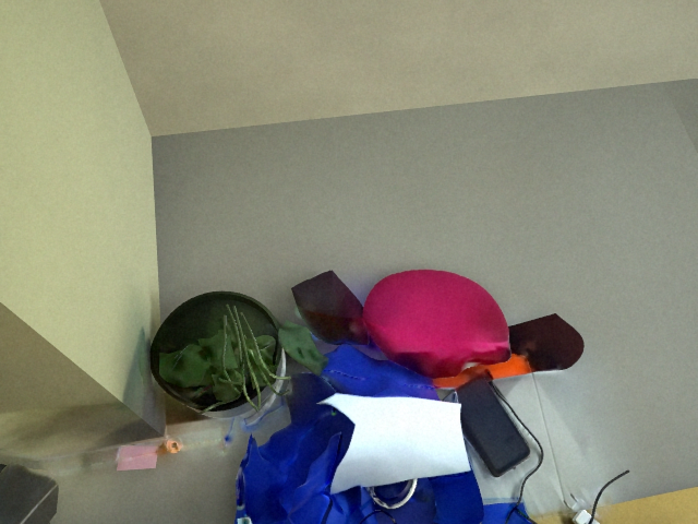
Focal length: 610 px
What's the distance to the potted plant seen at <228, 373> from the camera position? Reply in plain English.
I'd say 984 mm.

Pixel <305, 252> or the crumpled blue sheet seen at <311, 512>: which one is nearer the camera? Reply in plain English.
The crumpled blue sheet seen at <311, 512>, I think.

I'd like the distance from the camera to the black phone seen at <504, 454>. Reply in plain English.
Looks like 1065 mm.

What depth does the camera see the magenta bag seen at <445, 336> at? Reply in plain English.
Maybe 1103 mm.

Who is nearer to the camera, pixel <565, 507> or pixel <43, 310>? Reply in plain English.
Should be pixel <43, 310>.

